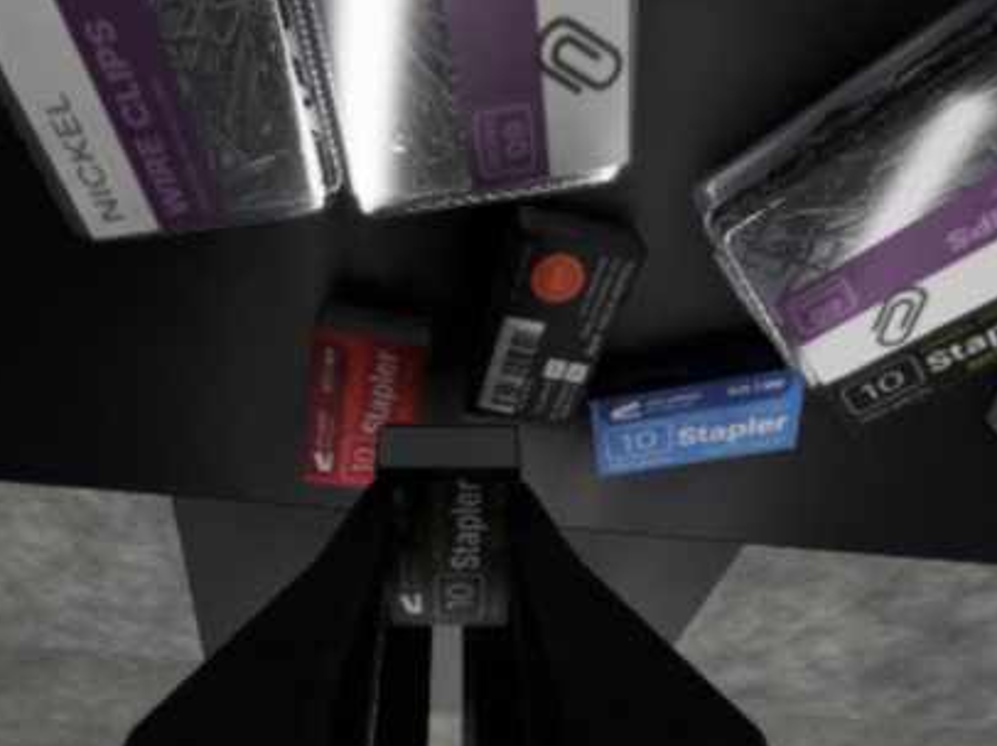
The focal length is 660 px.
the black staple box at (453,523), width
In cm, please. Format: JSON -> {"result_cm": 2.7}
What depth does the camera see the black staple box at (453,523) at, in cm? Format: JSON -> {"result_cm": 13.2}
I'd like the distance from the camera to the red staple box at (369,361). In cm, please. Format: JSON -> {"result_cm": 15.6}
